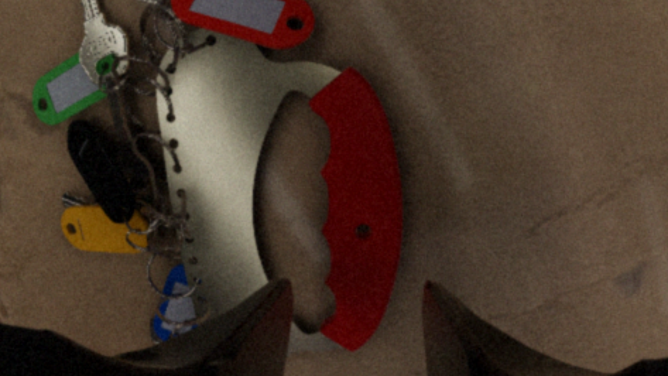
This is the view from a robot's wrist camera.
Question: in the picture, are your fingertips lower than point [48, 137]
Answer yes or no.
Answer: Yes.

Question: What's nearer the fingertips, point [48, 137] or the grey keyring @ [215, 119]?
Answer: grey keyring

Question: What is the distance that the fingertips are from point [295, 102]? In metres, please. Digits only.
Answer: 0.064

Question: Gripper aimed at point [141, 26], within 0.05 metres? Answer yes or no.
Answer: No.

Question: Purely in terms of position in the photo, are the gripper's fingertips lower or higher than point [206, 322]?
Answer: Higher.

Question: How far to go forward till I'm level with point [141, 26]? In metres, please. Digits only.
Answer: 0.059

